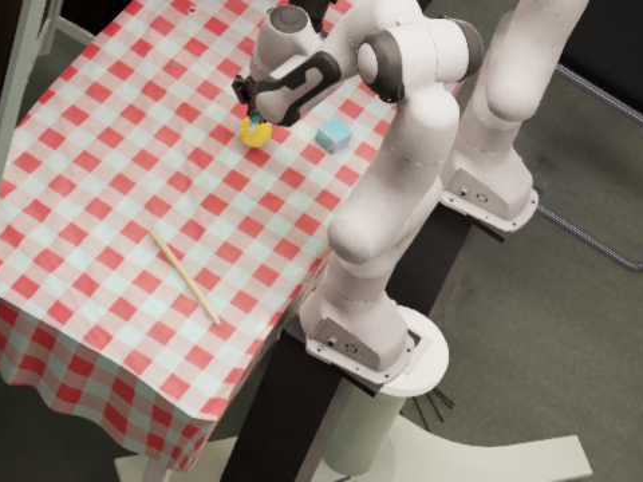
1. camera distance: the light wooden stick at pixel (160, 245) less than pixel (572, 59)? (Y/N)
Y
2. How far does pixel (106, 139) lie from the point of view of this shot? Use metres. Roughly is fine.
4.5
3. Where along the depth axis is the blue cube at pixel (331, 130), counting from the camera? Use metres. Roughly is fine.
4.6
